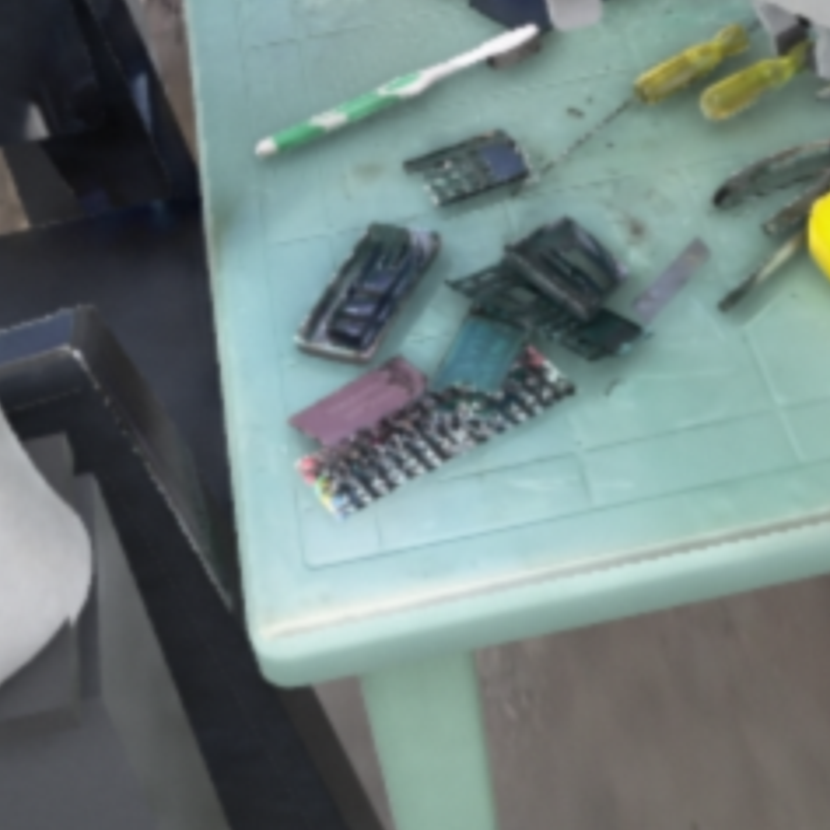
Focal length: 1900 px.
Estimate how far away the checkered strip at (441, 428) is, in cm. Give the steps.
True size ≈ 13.8 cm
Endpoints: (316, 493), (556, 369)
Apparent size = sqrt((556 - 316)^2 + (493 - 369)^2) = 270 px
Distance from the camera = focal length * true size / apparent size = 1900 * 13.8 / 270 = 97.1 cm
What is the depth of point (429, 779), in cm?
101.0
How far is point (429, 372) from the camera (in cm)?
98.1
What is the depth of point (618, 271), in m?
1.01
